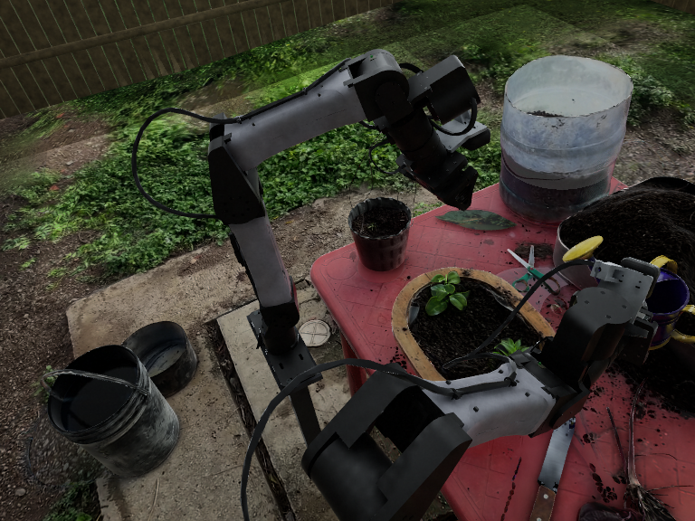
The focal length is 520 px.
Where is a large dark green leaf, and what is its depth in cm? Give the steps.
Location: (489, 220)
Opposite edges: (439, 219), (507, 219)
Span in the image = 507 - 439 = 68 px
Physical span ≈ 15.6 cm
Depth = focal length × physical span / span in the image = 520 × 15.6 / 68 = 119.3 cm
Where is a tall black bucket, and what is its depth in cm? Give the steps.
Location: (81, 405)
Opposite edges: (74, 360), (147, 471)
Span in the image = √((147 - 74)² + (471 - 360)²) = 133 px
Physical span ≈ 41.1 cm
Depth = focal length × physical span / span in the image = 520 × 41.1 / 133 = 160.7 cm
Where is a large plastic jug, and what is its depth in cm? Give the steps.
Location: (571, 111)
Opposite edges: (546, 226), (574, 56)
Span in the image = √((574 - 546)² + (226 - 56)²) = 172 px
Physical span ≈ 37.5 cm
Depth = focal length × physical span / span in the image = 520 × 37.5 / 172 = 113.4 cm
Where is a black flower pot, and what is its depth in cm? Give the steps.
Location: (376, 230)
Opposite edges: (373, 198), (395, 267)
Span in the image = √((395 - 373)² + (267 - 198)²) = 72 px
Physical span ≈ 16.0 cm
Depth = focal length × physical span / span in the image = 520 × 16.0 / 72 = 115.6 cm
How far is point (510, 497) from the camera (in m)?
0.77
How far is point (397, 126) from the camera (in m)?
0.69
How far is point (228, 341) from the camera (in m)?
1.92
